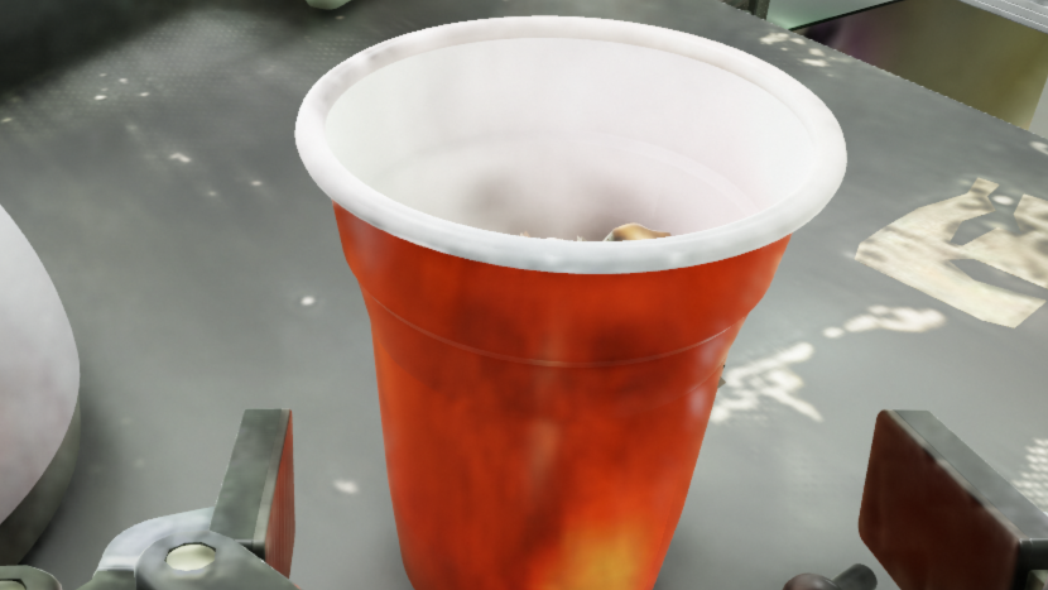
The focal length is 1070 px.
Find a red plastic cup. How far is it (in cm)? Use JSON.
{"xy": [578, 367], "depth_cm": 14.6}
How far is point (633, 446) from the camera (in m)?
0.162
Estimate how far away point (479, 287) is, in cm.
13.8
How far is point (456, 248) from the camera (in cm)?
13.1
